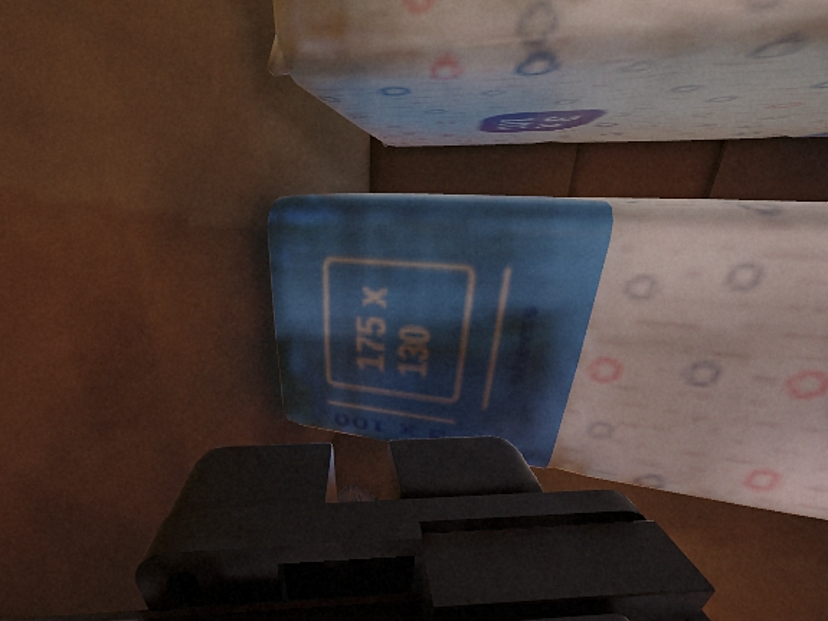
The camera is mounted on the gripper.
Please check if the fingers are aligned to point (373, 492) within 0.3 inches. no
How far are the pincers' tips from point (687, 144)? 10.3 inches.
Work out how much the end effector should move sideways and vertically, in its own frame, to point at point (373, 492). It's 0.4 inches right and 0.6 inches down in the gripper's frame.
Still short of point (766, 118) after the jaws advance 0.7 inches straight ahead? yes
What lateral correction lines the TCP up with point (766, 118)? Roughly 6.3 inches right.
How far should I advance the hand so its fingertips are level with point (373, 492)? About 0.5 inches along the axis.
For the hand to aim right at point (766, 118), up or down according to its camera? In the picture, up.
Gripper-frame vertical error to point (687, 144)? The up/down offset of point (687, 144) from the tool axis, in the gripper frame, is 5.7 inches up.
